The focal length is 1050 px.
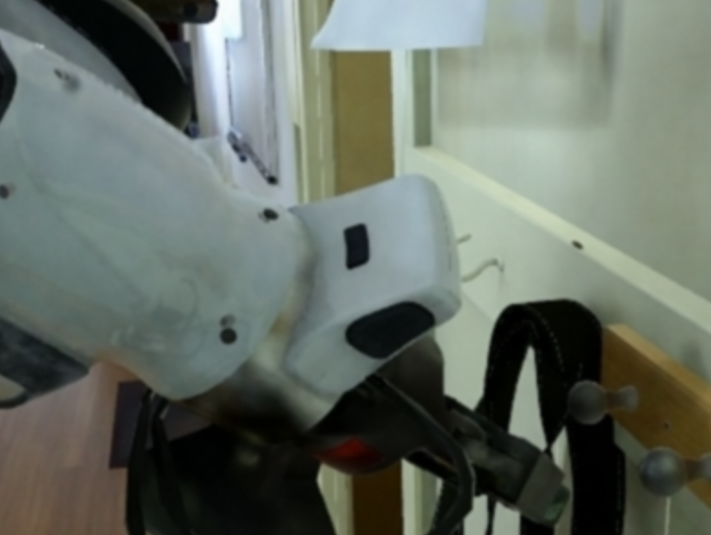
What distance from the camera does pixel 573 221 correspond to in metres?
0.625

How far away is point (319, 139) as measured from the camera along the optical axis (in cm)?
185.7

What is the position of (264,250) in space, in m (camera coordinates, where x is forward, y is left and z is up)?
(0.385, 0.032, 0.006)

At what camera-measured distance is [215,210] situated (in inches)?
14.56

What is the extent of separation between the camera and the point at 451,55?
0.885 m

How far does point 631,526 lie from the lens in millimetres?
565

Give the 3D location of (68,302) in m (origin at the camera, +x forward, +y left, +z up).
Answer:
(0.351, 0.093, -0.012)

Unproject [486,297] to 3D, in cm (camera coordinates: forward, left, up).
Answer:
(75.9, -9.5, -2.2)

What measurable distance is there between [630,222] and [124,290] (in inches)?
11.49

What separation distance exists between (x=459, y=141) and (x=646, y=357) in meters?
0.445

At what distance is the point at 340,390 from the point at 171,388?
6.3 cm

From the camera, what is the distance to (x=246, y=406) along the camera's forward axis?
0.398 metres

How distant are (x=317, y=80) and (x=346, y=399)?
4.789ft

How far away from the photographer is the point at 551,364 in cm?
54.4

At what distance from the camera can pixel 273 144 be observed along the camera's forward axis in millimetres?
2414

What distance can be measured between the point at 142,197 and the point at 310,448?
14.1 centimetres

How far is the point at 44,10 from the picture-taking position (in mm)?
443
